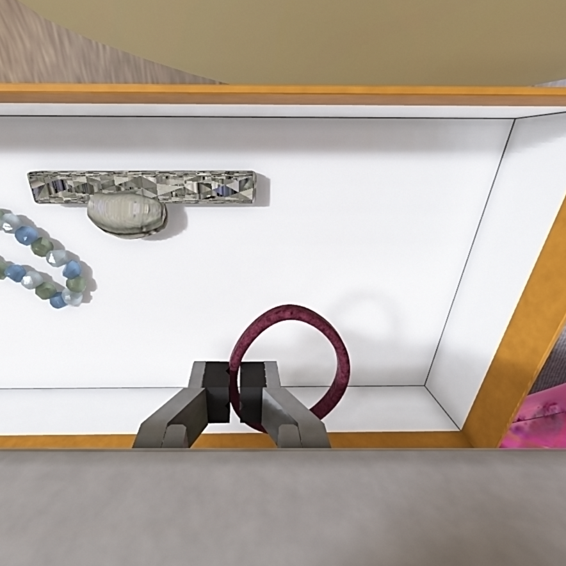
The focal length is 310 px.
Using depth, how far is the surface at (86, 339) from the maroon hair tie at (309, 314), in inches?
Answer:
6.3
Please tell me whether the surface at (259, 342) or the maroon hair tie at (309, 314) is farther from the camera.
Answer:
surface at (259, 342)
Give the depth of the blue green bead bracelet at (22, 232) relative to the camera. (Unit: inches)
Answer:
5.7
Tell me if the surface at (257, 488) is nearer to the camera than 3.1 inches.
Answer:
yes
